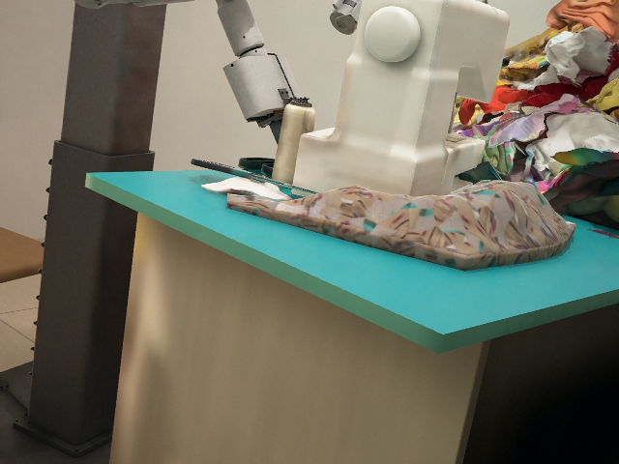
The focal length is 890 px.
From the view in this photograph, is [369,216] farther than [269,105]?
No

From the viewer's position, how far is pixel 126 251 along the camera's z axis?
1.685m

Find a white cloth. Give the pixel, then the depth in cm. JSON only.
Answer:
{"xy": [566, 60], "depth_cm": 186.9}

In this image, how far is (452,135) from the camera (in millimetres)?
1536

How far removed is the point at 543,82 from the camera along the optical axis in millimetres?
1957

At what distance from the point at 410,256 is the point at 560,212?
0.546 meters

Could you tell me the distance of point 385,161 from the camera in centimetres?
122.1

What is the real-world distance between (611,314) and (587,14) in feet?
3.366

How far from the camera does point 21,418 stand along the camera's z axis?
5.855 feet

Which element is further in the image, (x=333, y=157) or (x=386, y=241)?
(x=333, y=157)

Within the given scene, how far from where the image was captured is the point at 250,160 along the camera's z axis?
57.16 inches

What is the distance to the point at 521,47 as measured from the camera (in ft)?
7.038

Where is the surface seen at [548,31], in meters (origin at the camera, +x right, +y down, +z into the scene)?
(0.571, -0.479, 2.123)

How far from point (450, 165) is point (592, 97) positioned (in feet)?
2.100

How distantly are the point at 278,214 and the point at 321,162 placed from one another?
0.149m

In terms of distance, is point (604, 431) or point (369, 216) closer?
point (369, 216)

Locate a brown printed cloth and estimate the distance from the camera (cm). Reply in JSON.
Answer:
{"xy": [503, 217], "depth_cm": 114.8}

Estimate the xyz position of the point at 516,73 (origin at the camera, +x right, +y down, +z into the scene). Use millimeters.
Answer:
(481, -366, 2061)

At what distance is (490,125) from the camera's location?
1781mm
